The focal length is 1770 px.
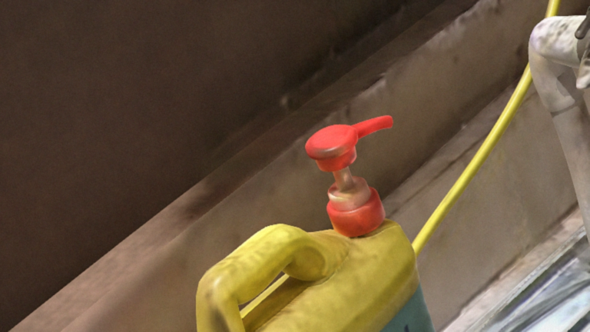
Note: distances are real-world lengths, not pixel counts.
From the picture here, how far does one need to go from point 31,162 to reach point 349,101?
24.3 cm

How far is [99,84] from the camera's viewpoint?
1.11m

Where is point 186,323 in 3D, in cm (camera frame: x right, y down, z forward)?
(-7.1, 10.2, 115.0)

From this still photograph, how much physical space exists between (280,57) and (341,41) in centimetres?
5.8

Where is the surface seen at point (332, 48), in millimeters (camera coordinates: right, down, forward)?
(26, -83, 1239)

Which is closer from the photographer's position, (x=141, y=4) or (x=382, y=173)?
(x=141, y=4)

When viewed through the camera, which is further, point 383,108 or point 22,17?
point 383,108

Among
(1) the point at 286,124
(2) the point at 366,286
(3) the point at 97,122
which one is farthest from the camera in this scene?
(1) the point at 286,124

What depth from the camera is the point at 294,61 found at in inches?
47.91

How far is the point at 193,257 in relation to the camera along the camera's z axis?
3.752 feet

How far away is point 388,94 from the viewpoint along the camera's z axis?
1241 millimetres

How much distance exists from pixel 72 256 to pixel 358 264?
0.642 ft

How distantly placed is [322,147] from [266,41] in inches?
7.37

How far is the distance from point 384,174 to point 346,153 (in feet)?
0.74

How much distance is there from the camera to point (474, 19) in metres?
1.29

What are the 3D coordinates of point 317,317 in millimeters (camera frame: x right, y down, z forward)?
(13, 87, 1016)

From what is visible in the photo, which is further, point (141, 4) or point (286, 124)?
point (286, 124)

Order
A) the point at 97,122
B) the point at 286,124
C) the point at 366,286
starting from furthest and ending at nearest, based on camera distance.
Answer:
1. the point at 286,124
2. the point at 97,122
3. the point at 366,286

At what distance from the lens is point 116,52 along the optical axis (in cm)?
111.2

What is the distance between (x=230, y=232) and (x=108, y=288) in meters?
0.10

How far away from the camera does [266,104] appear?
1.21 m

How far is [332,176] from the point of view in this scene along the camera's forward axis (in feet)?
3.99

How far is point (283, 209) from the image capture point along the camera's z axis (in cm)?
119.0
